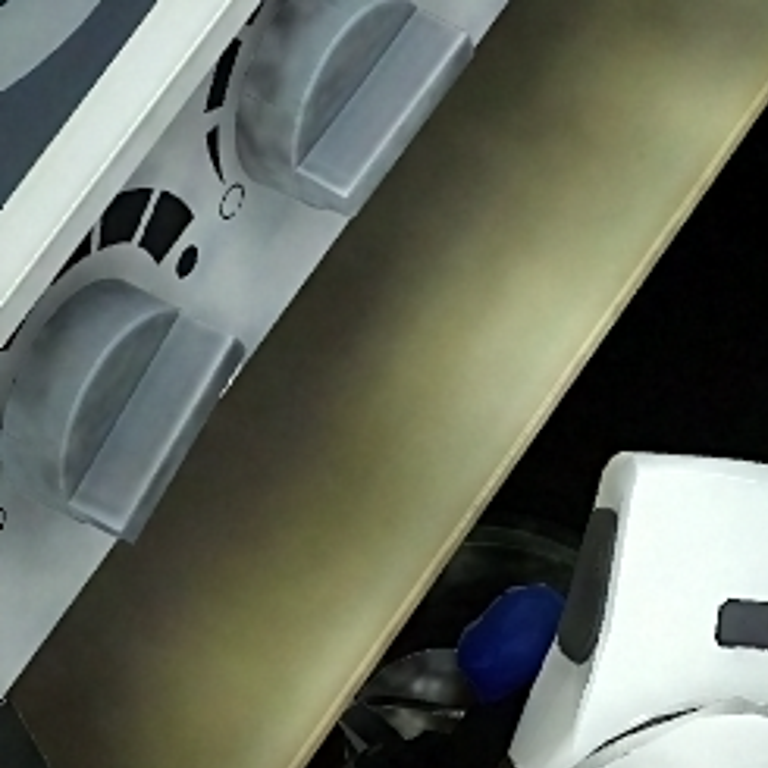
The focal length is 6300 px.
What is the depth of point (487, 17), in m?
1.125
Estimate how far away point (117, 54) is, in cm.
101.2
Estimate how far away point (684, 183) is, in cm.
130.3
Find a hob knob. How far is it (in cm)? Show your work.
Pixel: (95, 418)
Edges: (53, 510), (163, 301)
Size in the image = sqrt((163 - 53)^2 + (510 - 301)^2) = 236 px
Actual size: about 3.9 cm
Depth = focal length * actual size / size in the image = 6300 * 3.9 / 236 = 104.1 cm
